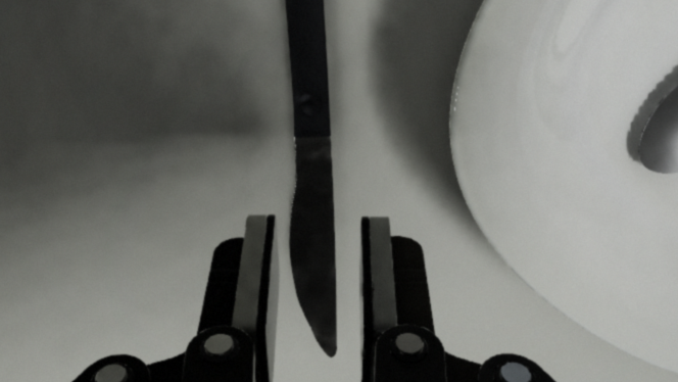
- the surface at [240, 30] camera distance: 203 mm
- farther of the black handled knife near [303, 12] and the surface at [284, 355]: the surface at [284, 355]
- depth of the surface at [188, 338]: 283 mm
- camera range to the surface at [256, 106]: 218 mm
